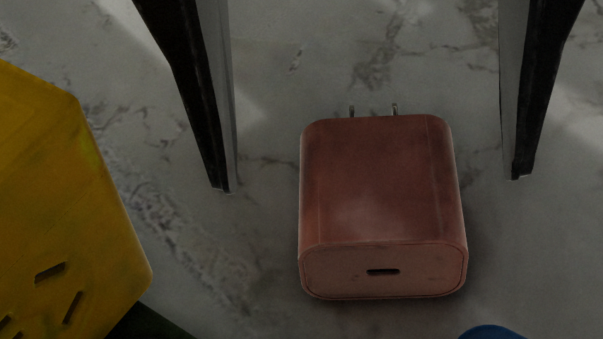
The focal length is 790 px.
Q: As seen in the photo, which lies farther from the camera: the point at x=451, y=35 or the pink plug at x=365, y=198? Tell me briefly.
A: That's the point at x=451, y=35.
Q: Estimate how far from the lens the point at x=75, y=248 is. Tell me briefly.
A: Somewhere near 154 millimetres.
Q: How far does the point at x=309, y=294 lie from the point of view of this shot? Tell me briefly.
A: Maybe 216 millimetres.
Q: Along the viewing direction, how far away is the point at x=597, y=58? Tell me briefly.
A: It's roughly 263 millimetres from the lens.
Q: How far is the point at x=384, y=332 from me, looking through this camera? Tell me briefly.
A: Depth: 207 millimetres.
